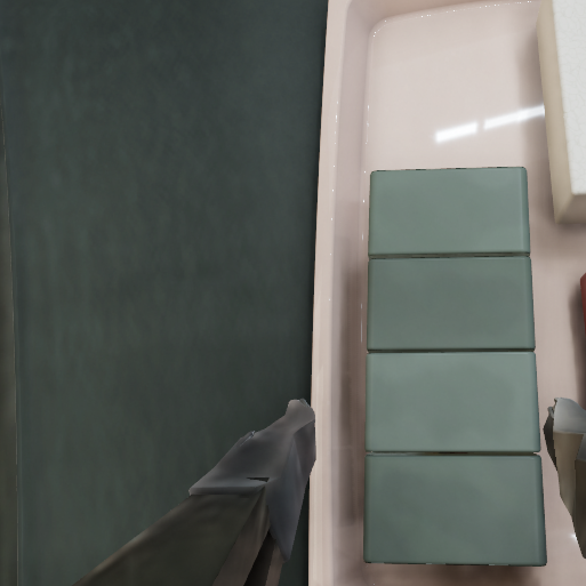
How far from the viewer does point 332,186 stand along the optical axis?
0.507 ft

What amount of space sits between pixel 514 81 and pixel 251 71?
89 millimetres

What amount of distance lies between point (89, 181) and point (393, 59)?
0.110m

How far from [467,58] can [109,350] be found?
0.485 ft

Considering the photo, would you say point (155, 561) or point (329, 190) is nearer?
point (155, 561)

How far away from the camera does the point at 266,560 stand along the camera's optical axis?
0.306ft

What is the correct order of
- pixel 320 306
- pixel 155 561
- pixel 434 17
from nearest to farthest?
1. pixel 155 561
2. pixel 320 306
3. pixel 434 17

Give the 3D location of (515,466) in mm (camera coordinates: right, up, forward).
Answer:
(46, -36, 97)

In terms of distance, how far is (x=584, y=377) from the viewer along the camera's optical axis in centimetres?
13.0

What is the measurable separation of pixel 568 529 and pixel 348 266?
9.5 centimetres

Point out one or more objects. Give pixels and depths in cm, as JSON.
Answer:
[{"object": "grey-green block", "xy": [500, 286], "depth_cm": 10.7}]

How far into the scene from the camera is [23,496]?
0.561ft

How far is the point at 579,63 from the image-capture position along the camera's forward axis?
0.130 meters

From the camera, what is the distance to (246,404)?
0.522ft

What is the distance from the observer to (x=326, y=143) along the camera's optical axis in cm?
15.9

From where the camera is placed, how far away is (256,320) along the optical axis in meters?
0.165

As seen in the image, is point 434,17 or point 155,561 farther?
point 434,17

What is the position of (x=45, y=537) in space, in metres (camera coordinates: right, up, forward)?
(-0.069, -0.071, 0.166)
